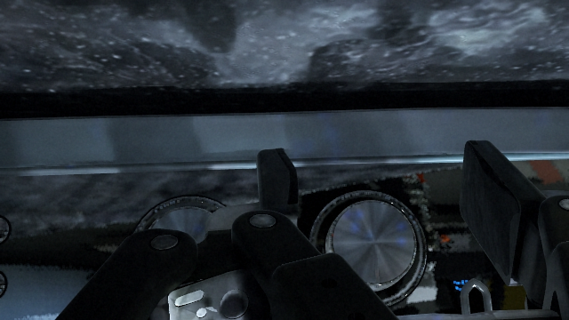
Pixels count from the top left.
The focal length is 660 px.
the spot at (439,91) distance from viewpoint: 23.3 cm
the spot at (438,27) distance from viewpoint: 18.9 cm
the spot at (134,143) distance from lens: 21.2 cm
viewer distance to the spot at (465,74): 22.1 cm
the spot at (527,268) depth value: 13.7 cm
the spot at (3,302) distance from viewpoint: 19.6 cm
